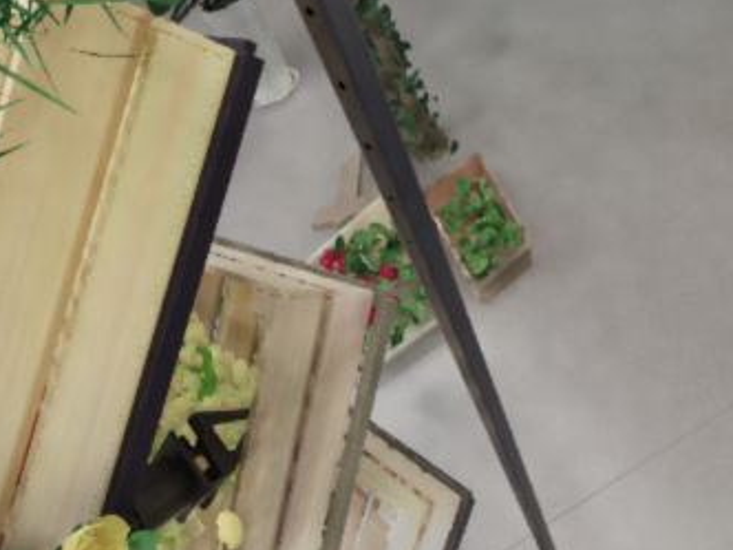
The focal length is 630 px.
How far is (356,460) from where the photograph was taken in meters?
0.679

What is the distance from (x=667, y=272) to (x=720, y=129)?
0.565m

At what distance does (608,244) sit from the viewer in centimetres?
180.6

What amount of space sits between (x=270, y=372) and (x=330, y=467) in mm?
164

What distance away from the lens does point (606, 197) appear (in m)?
1.910

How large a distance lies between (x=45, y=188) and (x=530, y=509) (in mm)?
851

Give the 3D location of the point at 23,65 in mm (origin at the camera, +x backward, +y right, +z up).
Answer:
(-318, -179, 110)

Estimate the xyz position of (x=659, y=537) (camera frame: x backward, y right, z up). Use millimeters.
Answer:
(-1333, 587, -524)

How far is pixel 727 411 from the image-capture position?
1.435 metres

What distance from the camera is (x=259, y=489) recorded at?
581 mm

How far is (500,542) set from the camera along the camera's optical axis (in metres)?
1.426

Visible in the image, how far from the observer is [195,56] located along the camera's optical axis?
0.398m

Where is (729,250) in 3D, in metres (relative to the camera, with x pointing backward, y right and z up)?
(-1.669, 0.933, 0.069)

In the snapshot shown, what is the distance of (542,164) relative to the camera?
208.2 cm

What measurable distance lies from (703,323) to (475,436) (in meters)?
0.613

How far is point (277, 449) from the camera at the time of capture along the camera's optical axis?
1.929ft
